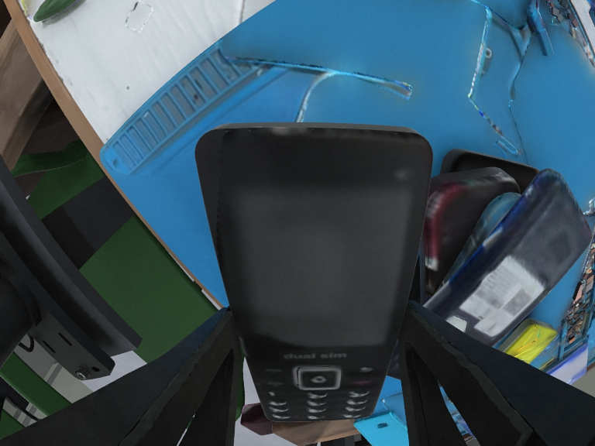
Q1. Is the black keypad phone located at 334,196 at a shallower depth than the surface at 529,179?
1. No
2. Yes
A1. 2

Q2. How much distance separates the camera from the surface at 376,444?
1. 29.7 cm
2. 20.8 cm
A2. 1

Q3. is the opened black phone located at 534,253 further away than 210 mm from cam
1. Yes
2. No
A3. 2

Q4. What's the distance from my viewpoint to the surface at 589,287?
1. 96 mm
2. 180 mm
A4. 2

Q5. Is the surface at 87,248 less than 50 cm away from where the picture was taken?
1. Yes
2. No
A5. 1

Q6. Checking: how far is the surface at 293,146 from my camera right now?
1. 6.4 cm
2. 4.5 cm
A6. 1

